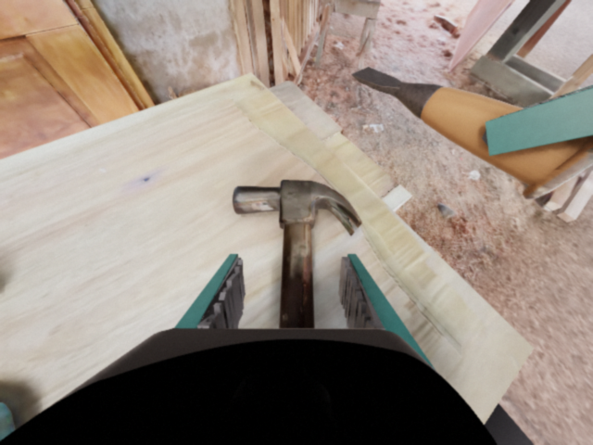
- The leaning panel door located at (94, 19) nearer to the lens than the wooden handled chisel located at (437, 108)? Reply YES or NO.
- NO.
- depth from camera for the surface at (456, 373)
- 16.9cm.
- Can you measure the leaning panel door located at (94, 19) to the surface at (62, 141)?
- 65.3cm.
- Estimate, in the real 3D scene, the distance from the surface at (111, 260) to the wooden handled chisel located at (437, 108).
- 31.9cm.
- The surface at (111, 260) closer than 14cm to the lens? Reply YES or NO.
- NO.
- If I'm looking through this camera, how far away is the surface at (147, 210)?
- 20.5cm.
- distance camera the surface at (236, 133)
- 25.7cm.
